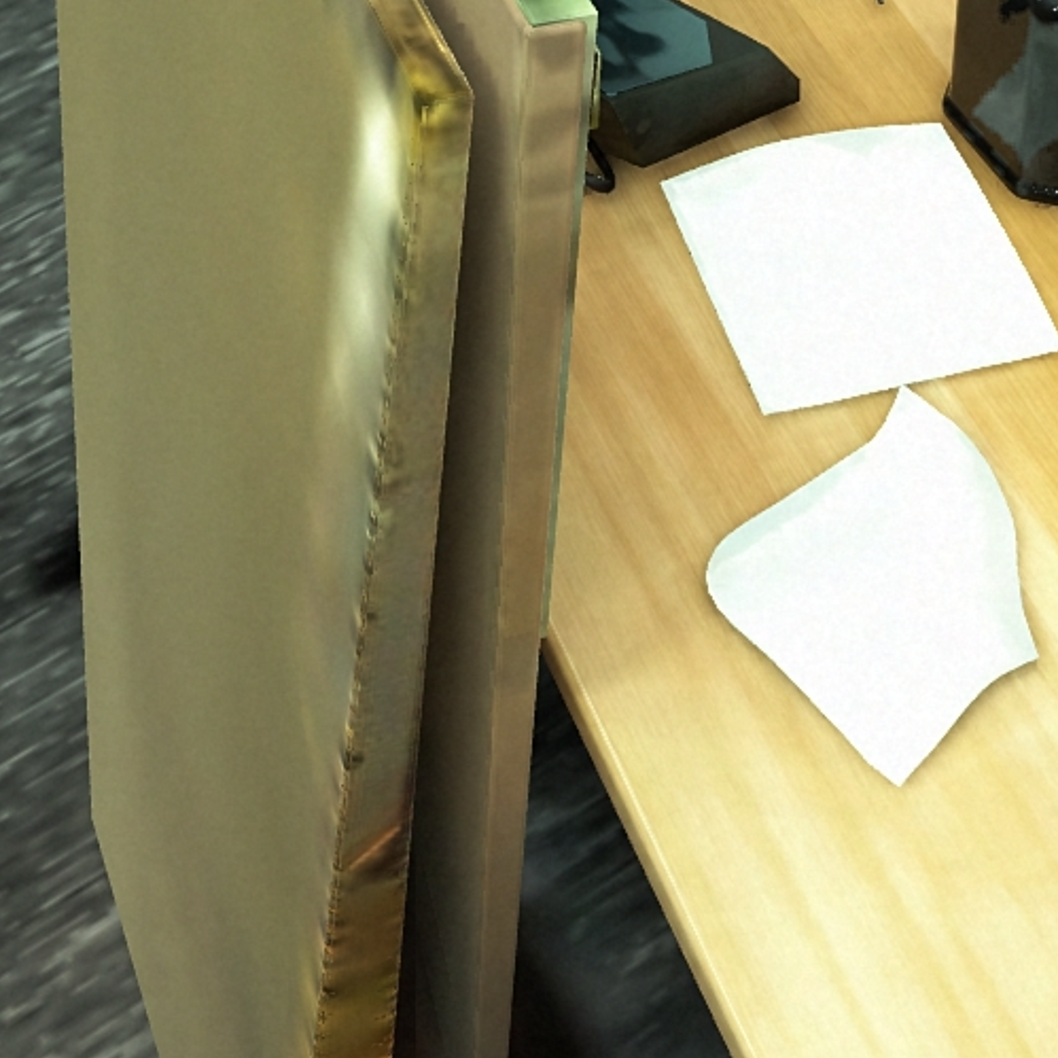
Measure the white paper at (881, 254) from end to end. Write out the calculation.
Real size ≈ 15.8 cm
Edges: (708, 293), (1002, 227)
Size in pixels = √((1002 - 708)² + (293 - 227)²) = 301 px
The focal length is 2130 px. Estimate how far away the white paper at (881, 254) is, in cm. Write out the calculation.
Distance from the camera = focal length · real size / size in pixels = 2130 · 15.8 / 301 = 111.8 cm
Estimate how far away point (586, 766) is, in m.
2.081
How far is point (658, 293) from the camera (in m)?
1.108
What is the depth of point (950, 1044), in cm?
85.3
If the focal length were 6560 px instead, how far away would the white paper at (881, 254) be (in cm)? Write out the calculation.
Distance from the camera = focal length · real size / size in pixels = 6560 · 15.8 / 301 = 344.3 cm
